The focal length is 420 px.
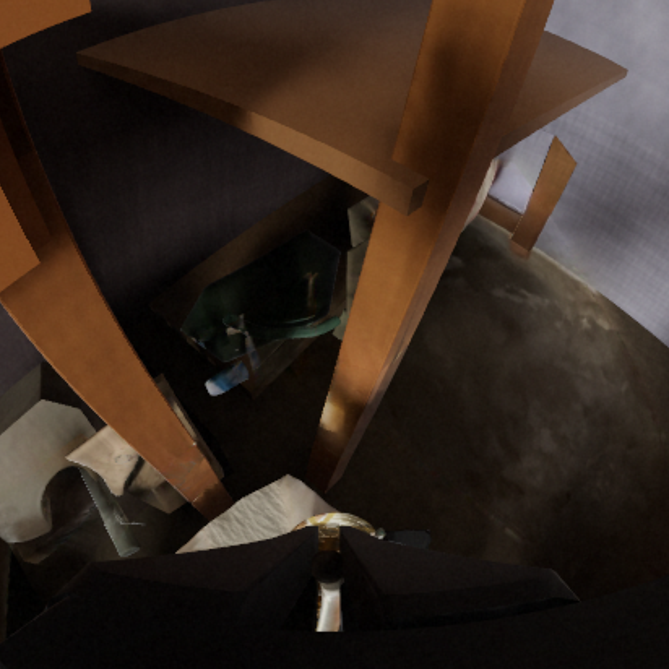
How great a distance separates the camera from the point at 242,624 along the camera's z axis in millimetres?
30

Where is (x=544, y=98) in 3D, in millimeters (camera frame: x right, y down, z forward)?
(246, -280, 398)

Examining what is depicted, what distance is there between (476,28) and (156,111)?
683 millimetres

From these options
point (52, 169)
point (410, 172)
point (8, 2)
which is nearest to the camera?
point (8, 2)

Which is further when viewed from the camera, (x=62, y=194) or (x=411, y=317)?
(x=62, y=194)

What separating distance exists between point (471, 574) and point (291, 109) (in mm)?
342

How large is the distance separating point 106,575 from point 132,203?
0.865 meters

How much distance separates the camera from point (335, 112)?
305 mm

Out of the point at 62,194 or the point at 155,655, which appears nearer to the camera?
the point at 155,655

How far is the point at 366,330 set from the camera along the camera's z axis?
15.42 inches

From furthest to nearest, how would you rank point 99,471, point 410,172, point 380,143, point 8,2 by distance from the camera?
1. point 99,471
2. point 380,143
3. point 410,172
4. point 8,2

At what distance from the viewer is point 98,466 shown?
43.5 centimetres

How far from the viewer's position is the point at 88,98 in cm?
53.9

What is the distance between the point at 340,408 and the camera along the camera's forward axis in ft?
1.697

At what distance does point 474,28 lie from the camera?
0.570 ft

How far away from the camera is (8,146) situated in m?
0.111

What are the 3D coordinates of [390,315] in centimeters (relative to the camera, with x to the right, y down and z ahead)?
(4.8, -1.6, 35.6)

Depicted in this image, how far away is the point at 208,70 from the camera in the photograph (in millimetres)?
366

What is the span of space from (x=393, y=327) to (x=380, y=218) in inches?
3.96

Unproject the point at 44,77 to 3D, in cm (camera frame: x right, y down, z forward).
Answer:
(-44.6, -40.0, 45.4)

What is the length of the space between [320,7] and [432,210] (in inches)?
24.76

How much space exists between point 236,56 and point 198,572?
50.6 cm
